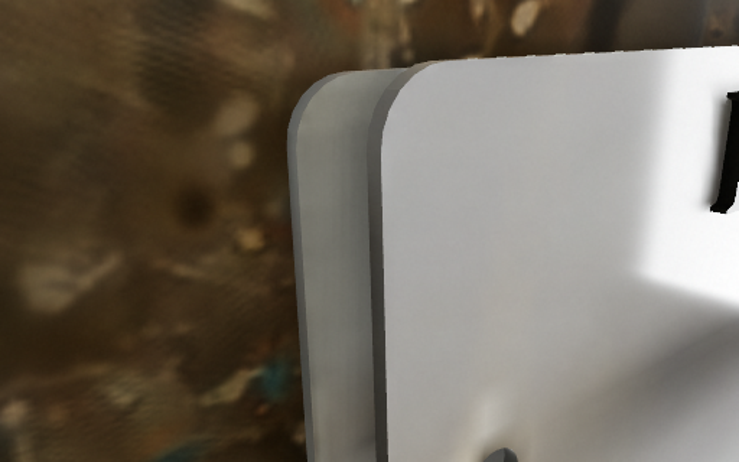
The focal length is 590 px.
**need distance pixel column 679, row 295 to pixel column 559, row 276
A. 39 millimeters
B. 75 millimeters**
A. 39 millimeters

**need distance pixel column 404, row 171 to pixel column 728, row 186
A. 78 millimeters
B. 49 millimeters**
A. 78 millimeters

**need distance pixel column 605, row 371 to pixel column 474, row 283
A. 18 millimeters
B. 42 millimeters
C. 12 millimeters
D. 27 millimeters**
B. 42 millimeters

